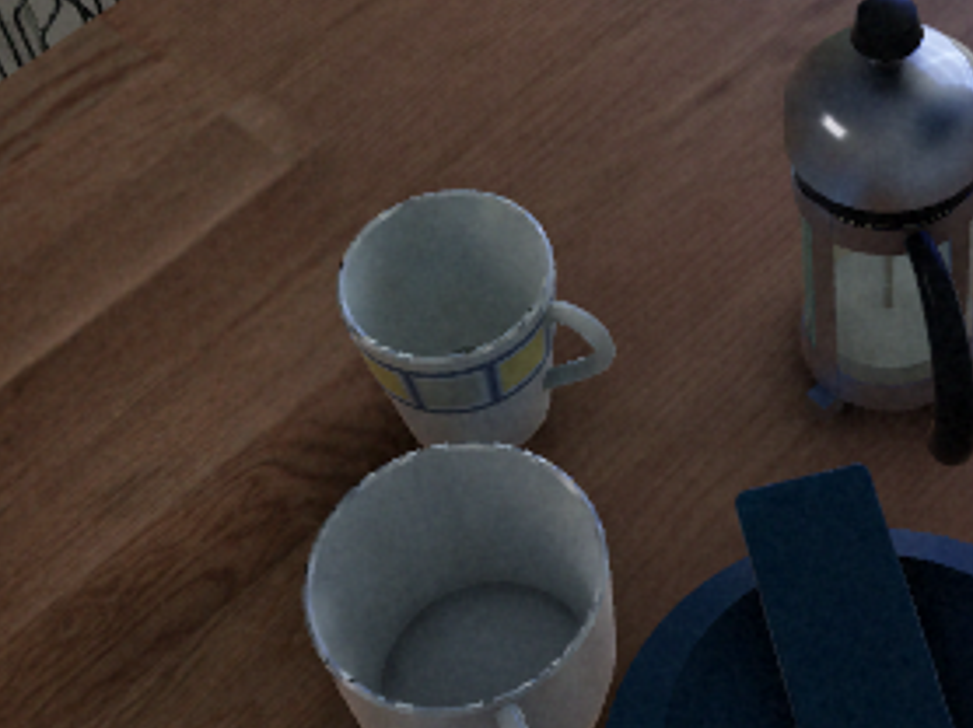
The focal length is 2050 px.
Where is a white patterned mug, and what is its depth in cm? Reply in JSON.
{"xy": [481, 306], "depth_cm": 79.9}
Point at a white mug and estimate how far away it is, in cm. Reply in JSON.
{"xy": [453, 586], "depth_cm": 73.9}
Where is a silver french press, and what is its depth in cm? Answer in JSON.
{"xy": [908, 327], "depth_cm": 73.2}
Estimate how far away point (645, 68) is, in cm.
91.2
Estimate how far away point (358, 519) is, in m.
0.69
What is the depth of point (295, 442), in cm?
79.7
